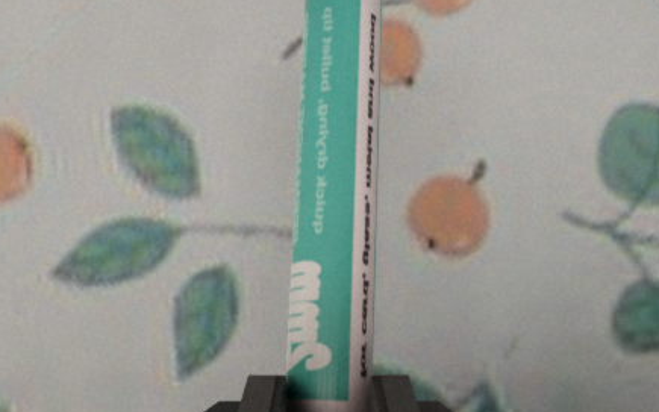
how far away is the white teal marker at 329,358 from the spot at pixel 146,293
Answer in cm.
11.7
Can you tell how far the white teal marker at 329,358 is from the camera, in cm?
14.9
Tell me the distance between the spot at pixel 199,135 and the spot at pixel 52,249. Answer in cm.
5.6
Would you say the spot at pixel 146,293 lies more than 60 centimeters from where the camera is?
no
